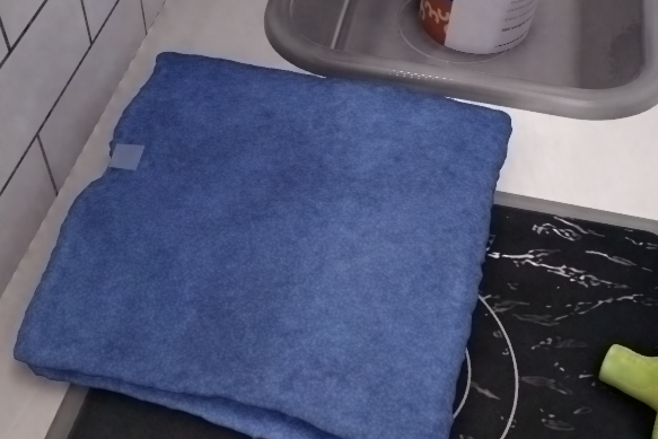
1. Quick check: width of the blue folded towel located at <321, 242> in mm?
Roughly 142 mm
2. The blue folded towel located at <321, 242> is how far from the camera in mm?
Roughly 268 mm
